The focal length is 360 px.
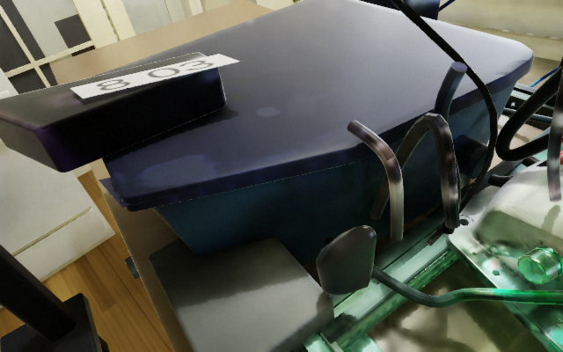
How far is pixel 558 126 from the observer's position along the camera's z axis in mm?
220

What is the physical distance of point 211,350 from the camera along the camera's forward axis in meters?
0.267

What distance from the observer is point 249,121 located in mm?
315

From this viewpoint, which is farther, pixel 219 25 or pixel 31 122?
pixel 219 25

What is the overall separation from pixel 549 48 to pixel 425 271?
95.0cm

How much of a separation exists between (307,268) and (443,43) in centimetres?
24.9

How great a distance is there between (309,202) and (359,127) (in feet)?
0.372

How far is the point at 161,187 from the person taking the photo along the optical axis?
264 millimetres

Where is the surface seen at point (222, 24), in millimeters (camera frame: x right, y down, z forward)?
(-171, -438, 1030)

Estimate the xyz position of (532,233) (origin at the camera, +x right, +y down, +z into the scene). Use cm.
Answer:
(18.5, 4.2, 26.3)

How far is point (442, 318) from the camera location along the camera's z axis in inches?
12.77

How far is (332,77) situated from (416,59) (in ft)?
0.288

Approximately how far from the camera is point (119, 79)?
0.307 metres

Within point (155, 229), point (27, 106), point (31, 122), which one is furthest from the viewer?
point (155, 229)

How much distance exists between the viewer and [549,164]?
0.235 meters

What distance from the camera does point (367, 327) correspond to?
313 millimetres

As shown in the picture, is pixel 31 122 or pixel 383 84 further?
pixel 383 84

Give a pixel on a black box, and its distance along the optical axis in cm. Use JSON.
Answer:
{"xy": [51, 123], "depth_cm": 27.2}
